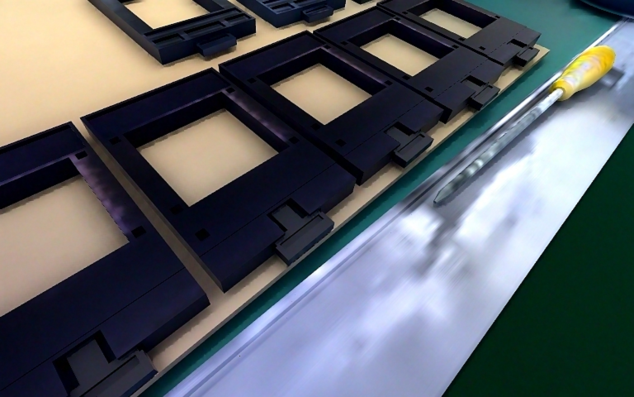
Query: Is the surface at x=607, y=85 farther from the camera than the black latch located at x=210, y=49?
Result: Yes.
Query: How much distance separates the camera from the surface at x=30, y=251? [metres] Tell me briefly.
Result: The scene depth at the surface at x=30, y=251 is 0.090 metres.
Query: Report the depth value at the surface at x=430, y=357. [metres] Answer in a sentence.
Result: The camera sees the surface at x=430, y=357 at a depth of 0.088 metres.
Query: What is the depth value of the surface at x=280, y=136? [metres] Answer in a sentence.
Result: From the lens, the surface at x=280, y=136 is about 0.116 metres away.
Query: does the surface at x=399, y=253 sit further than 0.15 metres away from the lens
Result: No.
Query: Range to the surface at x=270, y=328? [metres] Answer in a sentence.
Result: Seen from the camera, the surface at x=270, y=328 lies at a depth of 0.088 metres.
